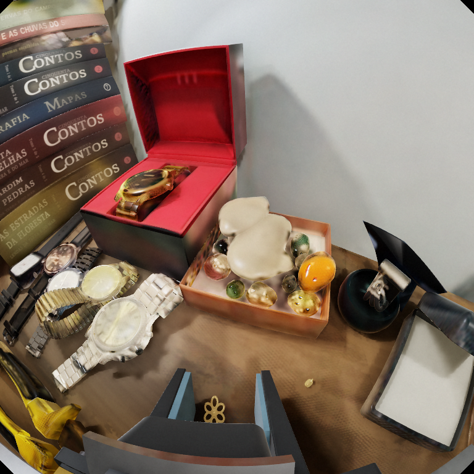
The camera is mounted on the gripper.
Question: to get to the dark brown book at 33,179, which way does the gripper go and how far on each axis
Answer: left by 8.6 in, up by 5.6 in, forward by 3.0 in

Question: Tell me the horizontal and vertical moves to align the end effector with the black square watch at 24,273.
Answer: left by 7.6 in, up by 1.8 in

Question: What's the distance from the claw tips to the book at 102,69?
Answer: 14.3 in

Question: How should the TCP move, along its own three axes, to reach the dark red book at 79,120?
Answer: left by 7.3 in, up by 8.7 in, forward by 4.4 in

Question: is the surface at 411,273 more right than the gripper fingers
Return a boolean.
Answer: true

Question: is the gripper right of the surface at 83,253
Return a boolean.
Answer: true

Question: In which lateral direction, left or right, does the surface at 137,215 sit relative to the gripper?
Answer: left

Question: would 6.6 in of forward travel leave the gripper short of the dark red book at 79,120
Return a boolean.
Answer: false

